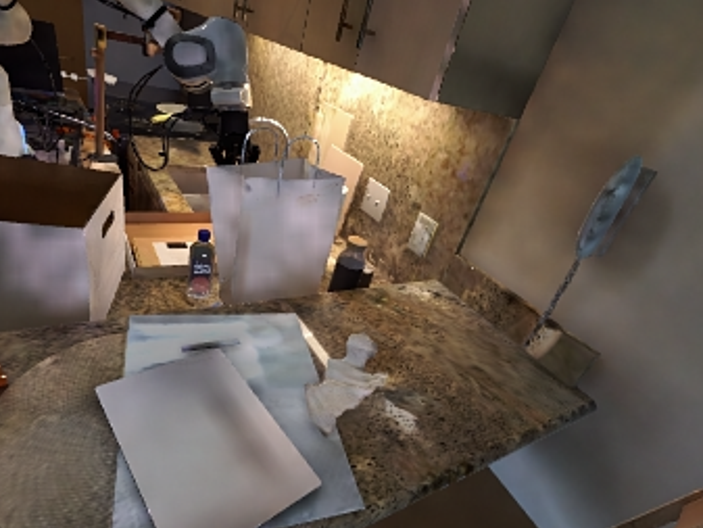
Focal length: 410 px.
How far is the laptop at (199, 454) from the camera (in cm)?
53.1
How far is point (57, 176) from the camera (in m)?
0.94
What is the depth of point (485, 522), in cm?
88.5
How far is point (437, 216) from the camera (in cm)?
117.8
